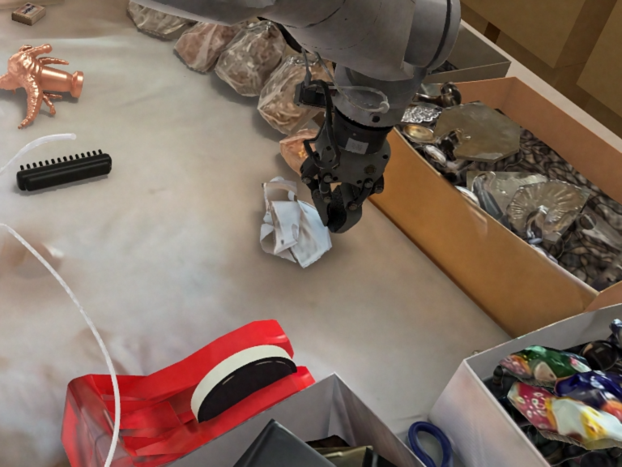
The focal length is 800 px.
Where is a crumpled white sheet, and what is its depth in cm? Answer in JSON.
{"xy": [293, 231], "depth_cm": 86.3}
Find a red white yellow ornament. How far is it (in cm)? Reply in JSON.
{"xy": [578, 414], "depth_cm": 64.9}
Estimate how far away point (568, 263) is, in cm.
86.9
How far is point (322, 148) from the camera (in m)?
0.805
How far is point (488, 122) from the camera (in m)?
0.926
